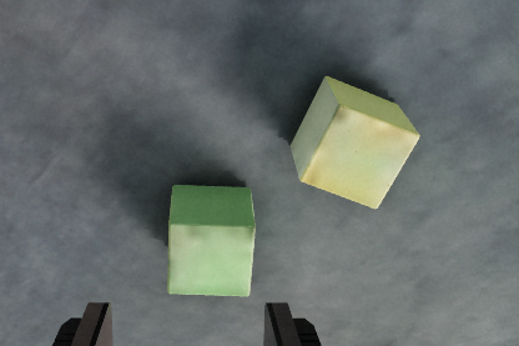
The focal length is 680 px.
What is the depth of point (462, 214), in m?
0.311
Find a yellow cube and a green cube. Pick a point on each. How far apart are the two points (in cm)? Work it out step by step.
Yellow cube: pixel (338, 141), depth ≈ 25.8 cm
Green cube: pixel (223, 241), depth ≈ 27.8 cm
Gap across the image ≈ 5.8 cm
Depth gap = 27.8 − 25.8 = 2.0 cm
Straight-line distance = √(gap across the image² + depth gap²) = √(5.8² + 2.0²) = 6.1 cm
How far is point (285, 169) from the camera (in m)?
0.302
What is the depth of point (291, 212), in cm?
31.2
